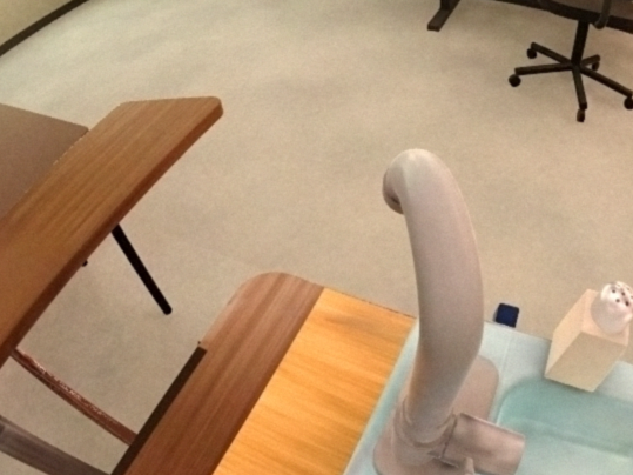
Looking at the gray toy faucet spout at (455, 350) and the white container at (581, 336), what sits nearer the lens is the gray toy faucet spout.
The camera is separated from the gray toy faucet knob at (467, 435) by 18 centimetres.
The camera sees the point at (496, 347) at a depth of 26 centimetres.
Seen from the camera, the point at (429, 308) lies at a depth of 12 centimetres.
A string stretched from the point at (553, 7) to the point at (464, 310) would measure 185 centimetres.
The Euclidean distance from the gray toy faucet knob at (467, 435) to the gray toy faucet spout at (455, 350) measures 9 centimetres.
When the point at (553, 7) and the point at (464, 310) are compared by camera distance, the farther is the point at (553, 7).
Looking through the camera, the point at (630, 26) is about 134 centimetres away.
